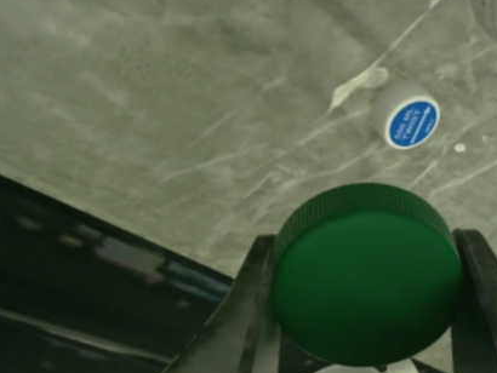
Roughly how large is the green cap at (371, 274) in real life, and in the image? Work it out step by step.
Physical size ≈ 3.7 cm
Edges: (273, 274), (462, 274)
Apparent size = 462 − 273 = 189 px
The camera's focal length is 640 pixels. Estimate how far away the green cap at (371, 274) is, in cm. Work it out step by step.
Depth = focal length × physical size / apparent size = 640 × 3.7 / 189 = 12.5 cm
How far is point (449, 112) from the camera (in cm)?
32.7
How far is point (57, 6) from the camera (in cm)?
22.1
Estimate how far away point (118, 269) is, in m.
0.307
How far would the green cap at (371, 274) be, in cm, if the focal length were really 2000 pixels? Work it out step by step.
Depth = focal length × physical size / apparent size = 2000 × 3.7 / 189 = 39.2 cm
